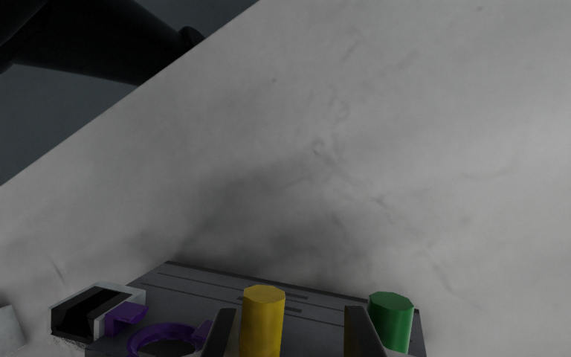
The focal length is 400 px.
which is deeper the surface at column 207, row 273 or the surface at column 569, row 166 Answer: The surface at column 207, row 273
Can you tell how far the surface at column 396, row 168 is from the camera? Answer: 22.5 centimeters
how far is it the surface at column 546, row 215 to the surface at column 195, row 319 Answer: 18.7 centimeters
Verify: the surface at column 357, row 208 has smaller depth from the camera than the surface at column 195, row 319. Answer: Nope
Along the viewing direction, how far away is the surface at column 546, row 215? Answer: 20.9 centimeters
Report the depth value at the surface at column 343, row 208. Answer: 23.5 centimeters
